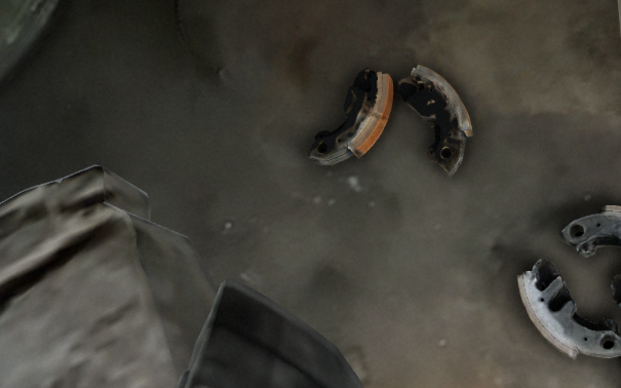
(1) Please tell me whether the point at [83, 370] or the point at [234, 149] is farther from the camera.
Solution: When the point at [83, 370] and the point at [234, 149] are compared by camera distance, the farther is the point at [234, 149].
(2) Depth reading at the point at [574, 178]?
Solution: Relative to the camera, the point at [574, 178] sits at a depth of 0.687 m.
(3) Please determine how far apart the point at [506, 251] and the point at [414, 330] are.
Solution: From the point at [506, 251] to the point at [414, 330] it is 0.088 m.
